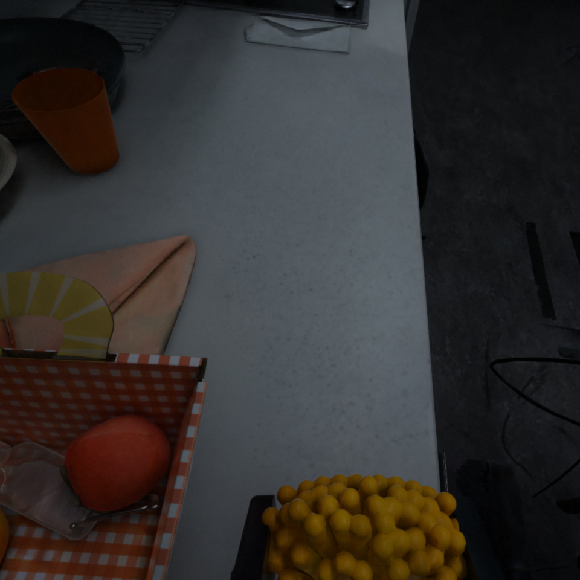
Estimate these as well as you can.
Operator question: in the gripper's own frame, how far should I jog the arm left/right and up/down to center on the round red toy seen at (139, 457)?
Left by 11.1 centimeters, down by 5.0 centimeters
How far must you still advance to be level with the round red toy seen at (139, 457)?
7.9 centimeters
